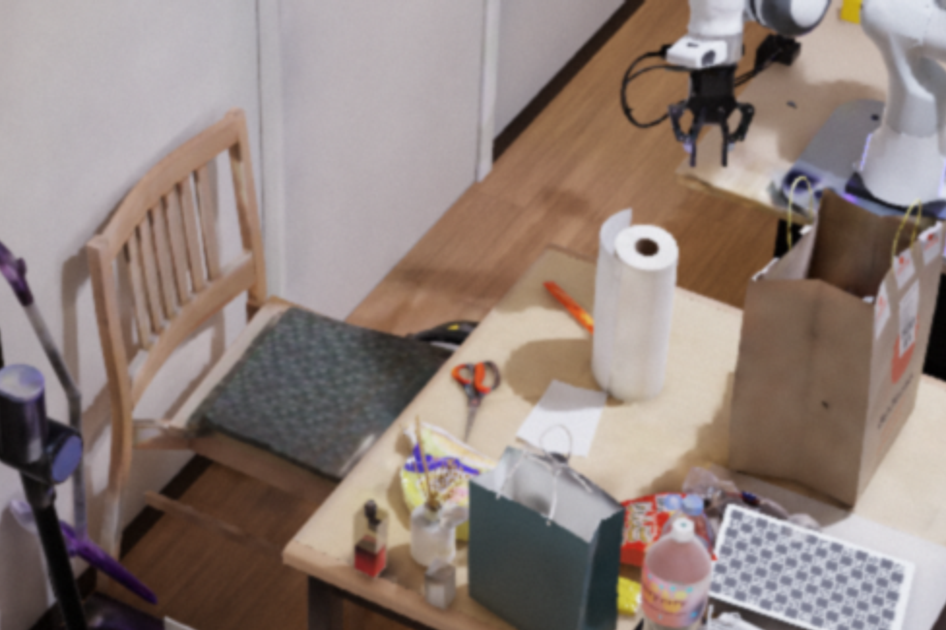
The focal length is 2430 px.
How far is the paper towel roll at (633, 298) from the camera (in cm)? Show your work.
Physical size ≈ 30.3 cm
Edge pixels: (622, 401), (641, 225)
Apparent size = √((641 − 622)² + (401 − 225)²) = 177 px
Distance = focal length × physical size ÷ apparent size = 2430 × 30.3 ÷ 177 = 416.0 cm
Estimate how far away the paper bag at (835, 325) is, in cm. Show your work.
Physical size ≈ 44.6 cm
Edge pixels: (803, 482), (860, 205)
Apparent size = √((860 − 803)² + (482 − 205)²) = 283 px
Distance = focal length × physical size ÷ apparent size = 2430 × 44.6 ÷ 283 = 383.0 cm
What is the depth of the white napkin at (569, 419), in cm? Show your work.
Physical size ≈ 10.8 cm
Edge pixels: (535, 407), (595, 428)
Apparent size = √((595 − 535)² + (428 − 407)²) = 64 px
Distance = focal length × physical size ÷ apparent size = 2430 × 10.8 ÷ 64 = 410.1 cm
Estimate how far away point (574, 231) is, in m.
5.616
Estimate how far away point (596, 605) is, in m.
3.596
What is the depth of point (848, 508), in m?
3.849
